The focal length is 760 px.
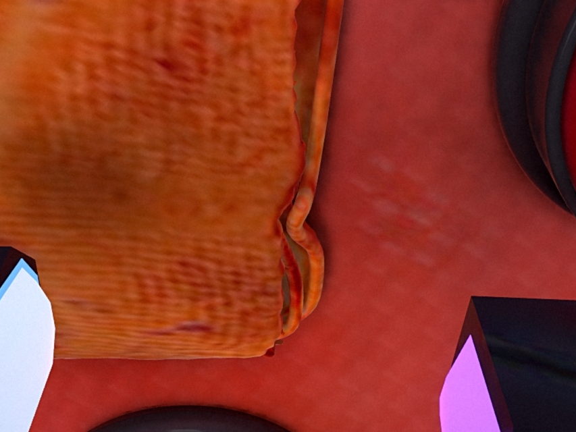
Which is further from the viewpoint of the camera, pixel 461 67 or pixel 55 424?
pixel 55 424

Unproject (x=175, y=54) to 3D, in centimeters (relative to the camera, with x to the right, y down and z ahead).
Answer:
(-1.8, -2.6, 12.1)

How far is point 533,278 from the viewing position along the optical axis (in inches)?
6.69

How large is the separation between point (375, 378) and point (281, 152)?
75mm

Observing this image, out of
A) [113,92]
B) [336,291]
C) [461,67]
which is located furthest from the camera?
[336,291]

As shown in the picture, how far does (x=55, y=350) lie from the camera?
162mm

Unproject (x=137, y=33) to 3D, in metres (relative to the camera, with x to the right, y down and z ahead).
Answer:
(-0.023, -0.028, 0.118)

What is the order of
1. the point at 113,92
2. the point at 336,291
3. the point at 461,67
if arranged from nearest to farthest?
the point at 113,92, the point at 461,67, the point at 336,291

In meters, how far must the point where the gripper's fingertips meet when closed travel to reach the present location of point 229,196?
0.037

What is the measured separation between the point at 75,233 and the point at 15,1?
0.043 meters

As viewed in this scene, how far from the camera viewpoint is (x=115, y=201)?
0.135 metres

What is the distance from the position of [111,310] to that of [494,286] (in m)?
0.084

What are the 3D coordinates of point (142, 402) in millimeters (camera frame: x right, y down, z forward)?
(-36, 46, 187)

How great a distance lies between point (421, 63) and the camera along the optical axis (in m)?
0.144

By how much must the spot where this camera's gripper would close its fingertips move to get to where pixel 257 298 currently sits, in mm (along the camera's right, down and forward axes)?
(-1, 3, 45)

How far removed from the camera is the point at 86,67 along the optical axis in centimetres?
12.2

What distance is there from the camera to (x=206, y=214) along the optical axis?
0.451 feet

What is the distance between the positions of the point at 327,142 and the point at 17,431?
0.284 feet

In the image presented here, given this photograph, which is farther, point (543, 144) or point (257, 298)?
point (257, 298)

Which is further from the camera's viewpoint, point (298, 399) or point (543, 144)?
point (298, 399)

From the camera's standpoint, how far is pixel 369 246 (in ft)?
0.540

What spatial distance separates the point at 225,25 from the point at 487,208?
7.2cm

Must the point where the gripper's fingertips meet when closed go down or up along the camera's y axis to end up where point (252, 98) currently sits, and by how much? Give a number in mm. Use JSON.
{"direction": "up", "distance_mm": 33}

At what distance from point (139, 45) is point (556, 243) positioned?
99mm

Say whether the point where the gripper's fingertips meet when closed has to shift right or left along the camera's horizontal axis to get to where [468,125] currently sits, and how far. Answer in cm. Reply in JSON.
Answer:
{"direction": "right", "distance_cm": 4.0}

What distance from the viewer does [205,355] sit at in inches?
6.35

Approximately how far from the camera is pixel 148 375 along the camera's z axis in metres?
0.182
